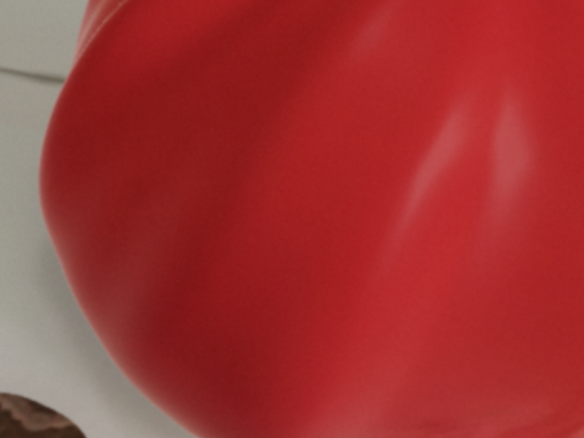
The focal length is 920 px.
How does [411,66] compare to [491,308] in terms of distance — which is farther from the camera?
[491,308]

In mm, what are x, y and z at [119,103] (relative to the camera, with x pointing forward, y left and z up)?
(276, 52, 35)

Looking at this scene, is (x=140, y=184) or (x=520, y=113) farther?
(x=140, y=184)

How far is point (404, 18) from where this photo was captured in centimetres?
24.4

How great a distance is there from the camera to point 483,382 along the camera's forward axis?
275 mm

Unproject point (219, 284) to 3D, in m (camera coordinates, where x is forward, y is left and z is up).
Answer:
(0.251, 0.020, -0.018)

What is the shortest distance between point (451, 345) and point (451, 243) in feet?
0.117

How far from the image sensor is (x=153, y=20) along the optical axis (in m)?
0.266

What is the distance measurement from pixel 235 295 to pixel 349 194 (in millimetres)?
43

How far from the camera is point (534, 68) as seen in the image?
25.4 centimetres

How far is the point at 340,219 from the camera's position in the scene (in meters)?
0.236

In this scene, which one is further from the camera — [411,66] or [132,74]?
[132,74]

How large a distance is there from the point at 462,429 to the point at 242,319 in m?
0.084

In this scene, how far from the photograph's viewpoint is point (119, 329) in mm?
288

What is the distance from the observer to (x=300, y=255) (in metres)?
0.240

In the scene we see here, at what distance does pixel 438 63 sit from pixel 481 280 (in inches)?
2.44

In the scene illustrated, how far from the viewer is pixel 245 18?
10.23 inches
